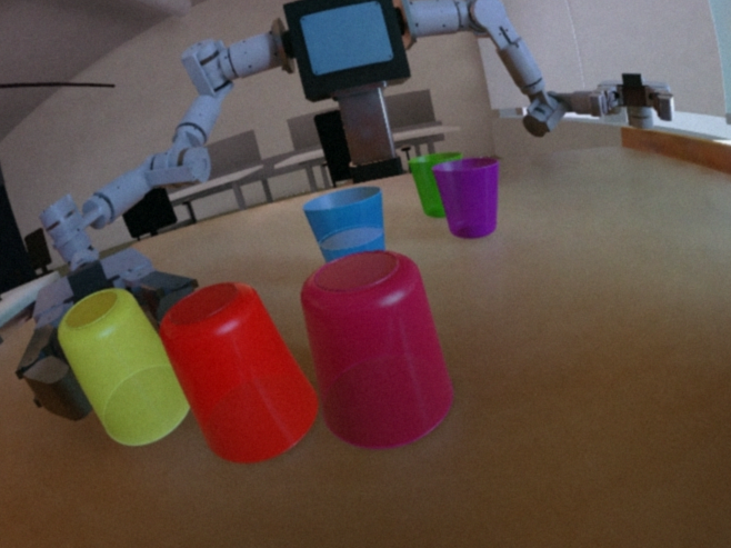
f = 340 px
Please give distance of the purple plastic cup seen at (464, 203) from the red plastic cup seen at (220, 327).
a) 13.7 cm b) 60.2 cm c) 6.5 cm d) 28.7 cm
d) 28.7 cm
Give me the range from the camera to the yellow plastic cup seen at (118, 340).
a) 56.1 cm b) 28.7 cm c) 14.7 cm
c) 14.7 cm
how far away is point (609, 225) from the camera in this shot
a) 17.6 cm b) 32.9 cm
b) 32.9 cm
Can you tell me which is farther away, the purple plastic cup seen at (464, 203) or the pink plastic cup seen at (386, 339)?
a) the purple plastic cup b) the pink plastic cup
a) the purple plastic cup
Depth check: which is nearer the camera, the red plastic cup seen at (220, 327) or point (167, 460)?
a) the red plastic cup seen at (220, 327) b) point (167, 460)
a) the red plastic cup seen at (220, 327)
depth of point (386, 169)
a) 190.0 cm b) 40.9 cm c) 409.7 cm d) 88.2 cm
d) 88.2 cm
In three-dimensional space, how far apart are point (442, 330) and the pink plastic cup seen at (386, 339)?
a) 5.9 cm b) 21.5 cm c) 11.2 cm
c) 11.2 cm
